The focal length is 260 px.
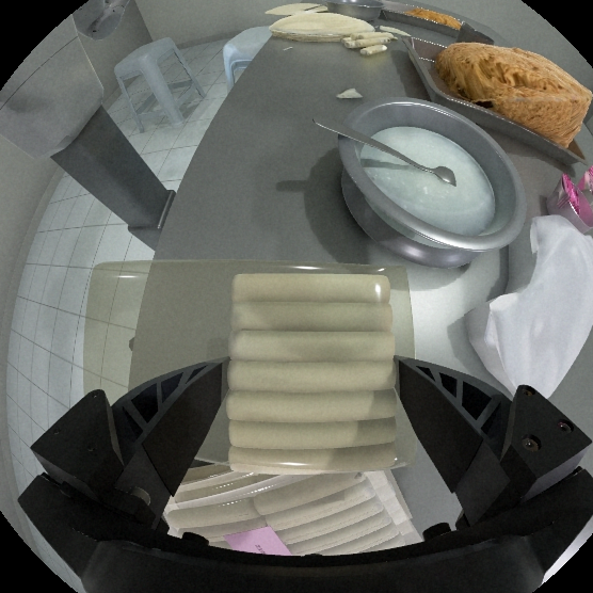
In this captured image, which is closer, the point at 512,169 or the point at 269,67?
the point at 512,169

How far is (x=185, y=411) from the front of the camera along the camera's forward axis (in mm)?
74

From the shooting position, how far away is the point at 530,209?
221mm

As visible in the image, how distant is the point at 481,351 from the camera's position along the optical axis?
17.9 cm

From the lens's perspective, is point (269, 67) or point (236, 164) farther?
point (269, 67)

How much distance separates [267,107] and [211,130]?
8.3 centimetres

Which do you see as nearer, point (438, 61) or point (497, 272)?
point (497, 272)

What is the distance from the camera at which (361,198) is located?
0.703ft

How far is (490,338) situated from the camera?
159 millimetres

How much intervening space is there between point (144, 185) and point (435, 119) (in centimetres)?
53.6

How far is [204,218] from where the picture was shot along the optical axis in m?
0.24

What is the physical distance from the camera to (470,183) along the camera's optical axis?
19.5 centimetres

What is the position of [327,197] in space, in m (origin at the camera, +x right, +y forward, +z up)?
(0.030, 0.238, 0.097)

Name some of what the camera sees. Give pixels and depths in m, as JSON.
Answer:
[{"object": "plastic stool", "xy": [146, 62], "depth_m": 0.934}, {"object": "steel tray", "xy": [427, 73], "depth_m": 0.241}, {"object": "white bag", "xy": [555, 309], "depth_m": 0.131}]

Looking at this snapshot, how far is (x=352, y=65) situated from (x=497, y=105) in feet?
0.83

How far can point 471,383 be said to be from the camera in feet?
0.23

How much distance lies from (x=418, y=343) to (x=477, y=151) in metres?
0.22

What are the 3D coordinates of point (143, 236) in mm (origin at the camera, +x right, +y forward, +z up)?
(-391, 559, 154)
